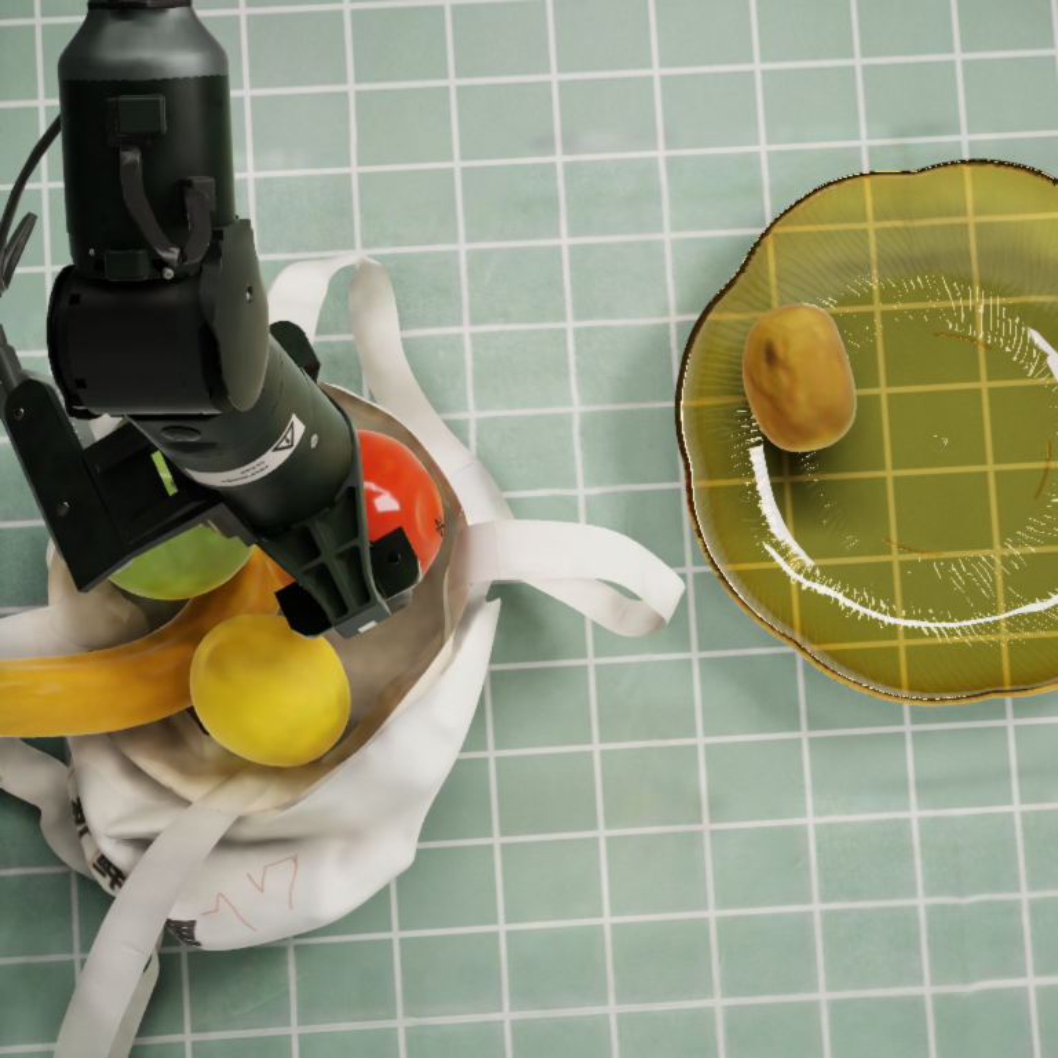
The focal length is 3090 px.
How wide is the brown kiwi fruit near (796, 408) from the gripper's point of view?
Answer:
approximately 0.05m
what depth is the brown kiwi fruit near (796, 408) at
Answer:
approximately 1.36m
